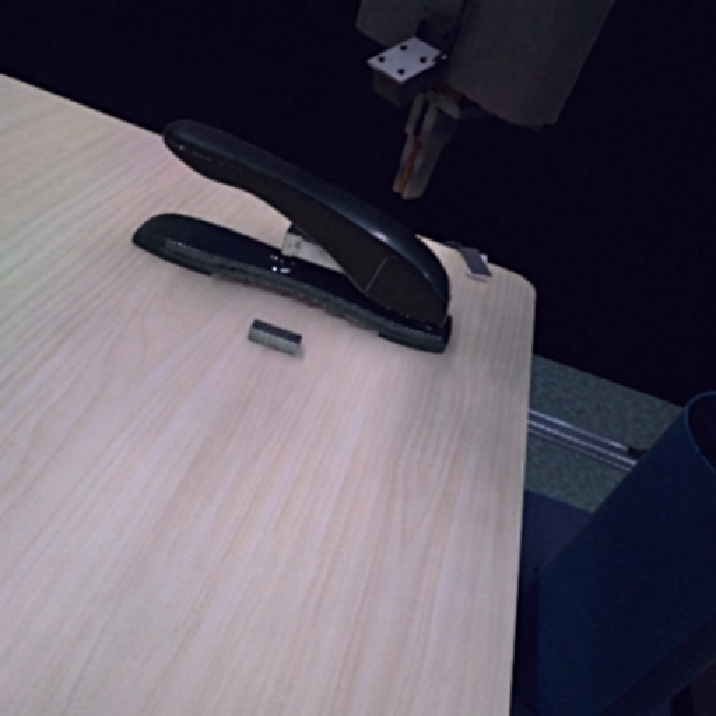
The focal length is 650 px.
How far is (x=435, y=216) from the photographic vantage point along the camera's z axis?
154.6 centimetres

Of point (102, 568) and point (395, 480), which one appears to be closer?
point (102, 568)

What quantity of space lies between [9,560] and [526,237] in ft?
4.72

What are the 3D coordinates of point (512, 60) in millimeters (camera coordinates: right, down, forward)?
(79, -151, 332)

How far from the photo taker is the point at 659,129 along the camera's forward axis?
135.3 cm

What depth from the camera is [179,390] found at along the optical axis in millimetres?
382

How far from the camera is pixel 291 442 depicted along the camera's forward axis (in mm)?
376

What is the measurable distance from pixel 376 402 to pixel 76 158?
1.114 feet

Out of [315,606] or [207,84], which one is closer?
[315,606]

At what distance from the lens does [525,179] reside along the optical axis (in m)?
1.48

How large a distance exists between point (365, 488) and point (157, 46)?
144.8cm

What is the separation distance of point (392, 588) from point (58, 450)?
18.1 centimetres

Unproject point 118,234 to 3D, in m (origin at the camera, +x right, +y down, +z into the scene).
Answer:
(-0.177, -0.092, 0.483)

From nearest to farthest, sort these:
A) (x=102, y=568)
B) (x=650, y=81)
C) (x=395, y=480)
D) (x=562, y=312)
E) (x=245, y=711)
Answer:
(x=245, y=711), (x=102, y=568), (x=395, y=480), (x=650, y=81), (x=562, y=312)

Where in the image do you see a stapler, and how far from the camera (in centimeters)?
(369,271), 45.3 centimeters

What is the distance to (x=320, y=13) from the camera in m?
1.30

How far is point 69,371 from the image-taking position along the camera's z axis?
37.0 centimetres

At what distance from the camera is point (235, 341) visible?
0.43 metres
